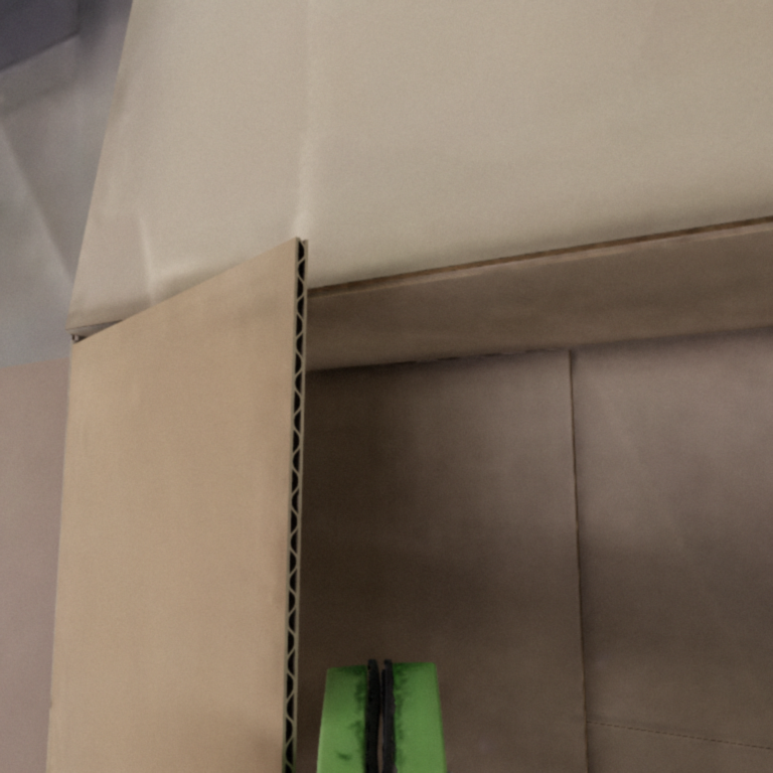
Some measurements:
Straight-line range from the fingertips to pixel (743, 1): 6.1 inches.
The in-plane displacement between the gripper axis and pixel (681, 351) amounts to 3.7 inches right and 2.1 inches up.
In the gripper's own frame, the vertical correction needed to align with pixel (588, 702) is 2.2 inches down.
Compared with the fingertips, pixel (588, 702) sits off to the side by 2.6 inches right.
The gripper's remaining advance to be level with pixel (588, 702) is 3.3 inches.
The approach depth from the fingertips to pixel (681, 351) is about 4.1 inches.
